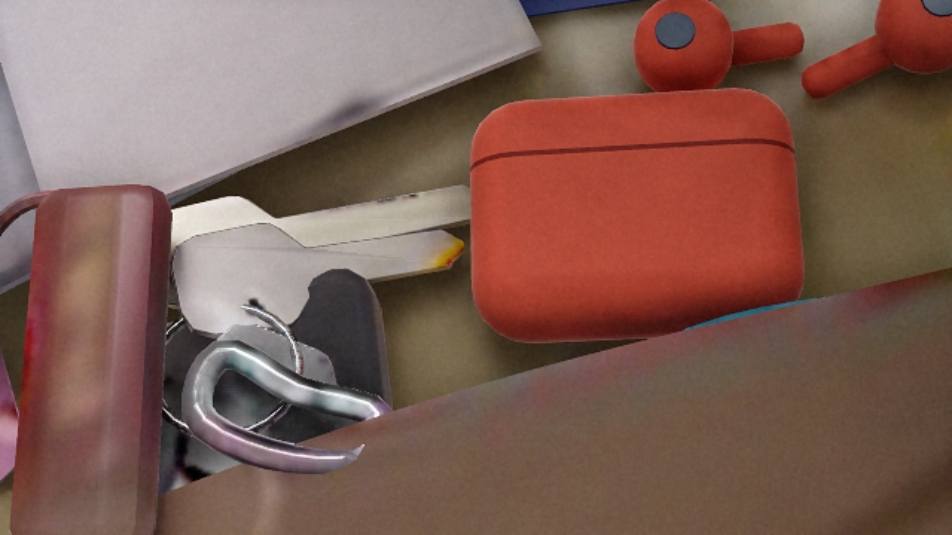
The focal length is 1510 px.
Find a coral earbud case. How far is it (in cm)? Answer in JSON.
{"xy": [622, 207], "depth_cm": 25.1}
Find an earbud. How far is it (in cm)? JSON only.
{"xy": [673, 40], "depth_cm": 26.5}
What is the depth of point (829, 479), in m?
0.223
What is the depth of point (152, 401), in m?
0.238
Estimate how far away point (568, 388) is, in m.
0.234
